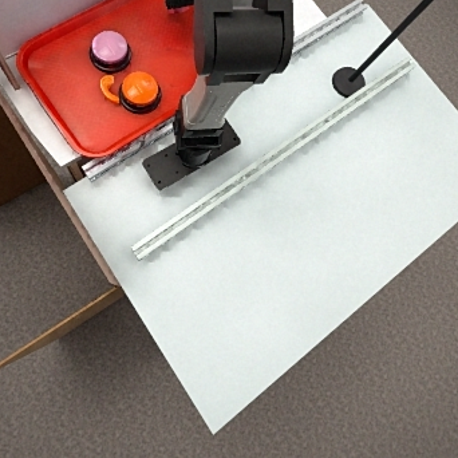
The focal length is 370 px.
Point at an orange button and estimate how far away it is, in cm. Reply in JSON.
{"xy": [135, 93], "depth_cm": 73.3}
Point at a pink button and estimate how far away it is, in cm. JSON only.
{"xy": [114, 51], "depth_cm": 75.1}
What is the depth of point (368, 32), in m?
0.923
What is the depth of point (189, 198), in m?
0.768
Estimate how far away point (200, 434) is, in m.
1.305
